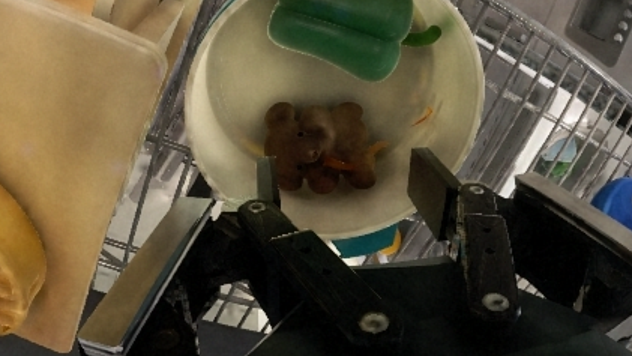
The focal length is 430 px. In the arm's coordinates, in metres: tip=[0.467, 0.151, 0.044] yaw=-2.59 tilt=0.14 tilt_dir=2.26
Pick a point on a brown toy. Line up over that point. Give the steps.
Brown toy: at (303, 152)
Going straight down, the gripper lands at: (322, 118)
Offset right in the picture ≈ -0.012 m
Offset up in the picture ≈ -0.009 m
Picture right, in the arm's axes = (cos(yaw), sin(yaw)) = (cos(-2.59), sin(-2.59)) = (-0.852, -0.524)
Picture up, in the arm's axes = (-sin(yaw), cos(yaw)) = (0.524, -0.852)
Move = offset right × picture right + offset up × picture up = -0.012 × (-0.852, -0.524) + (-0.009) × (0.524, -0.852) = (0.006, 0.014) m
New position = tip + move = (0.467, 0.151) + (0.006, 0.014) = (0.473, 0.165) m
Length of the move = √(0.006² + 0.014²) = 0.015 m
Lined up before moving (within 0.02 m)? 0.015 < 0.02, so yes
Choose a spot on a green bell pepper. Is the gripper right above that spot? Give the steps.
Green bell pepper: at (332, 9)
Going straight down, the gripper lands at: (322, 118)
Offset right in the picture ≈ -0.001 m
Offset up in the picture ≈ 0.061 m
Picture right, in the arm's axes = (cos(yaw), sin(yaw)) = (cos(-2.59), sin(-2.59)) = (-0.852, -0.524)
Picture up, in the arm's axes = (-sin(yaw), cos(yaw)) = (0.524, -0.852)
Move = offset right × picture right + offset up × picture up = -0.001 × (-0.852, -0.524) + 0.061 × (0.524, -0.852) = (0.033, -0.051) m
New position = tip + move = (0.467, 0.151) + (0.033, -0.051) = (0.500, 0.100) m
Length of the move = √(0.033² + (-0.051)²) = 0.061 m
Lined up (within 0.02 m)? 0.061 ≥ 0.02, so no
